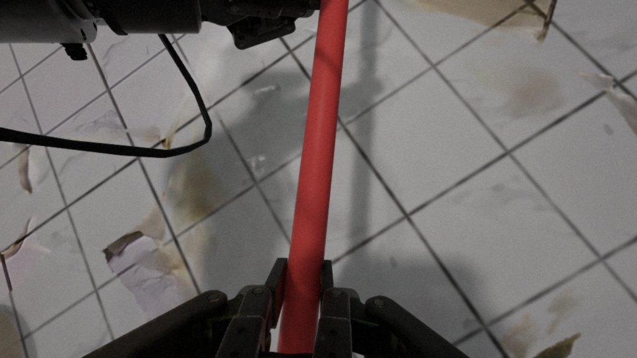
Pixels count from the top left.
the red broom @ (309, 198) camera depth - 14.6 cm.
camera-to-spot at pixel (52, 17) distance - 11.8 cm.
the spot at pixel (324, 235) distance from lens - 14.7 cm.
